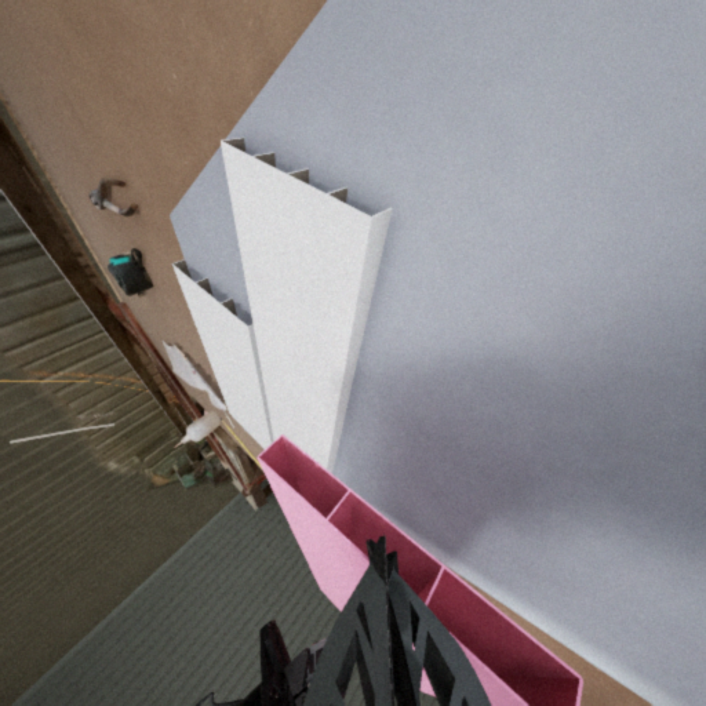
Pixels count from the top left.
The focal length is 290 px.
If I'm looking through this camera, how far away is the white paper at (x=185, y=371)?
approx. 76.8 cm
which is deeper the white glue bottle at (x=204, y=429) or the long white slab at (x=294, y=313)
the white glue bottle
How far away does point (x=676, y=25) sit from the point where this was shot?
approx. 6.3 cm
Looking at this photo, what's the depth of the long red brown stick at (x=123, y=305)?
approx. 87.1 cm
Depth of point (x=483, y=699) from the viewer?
approx. 6.5 cm
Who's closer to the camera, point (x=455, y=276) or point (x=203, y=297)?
point (x=455, y=276)
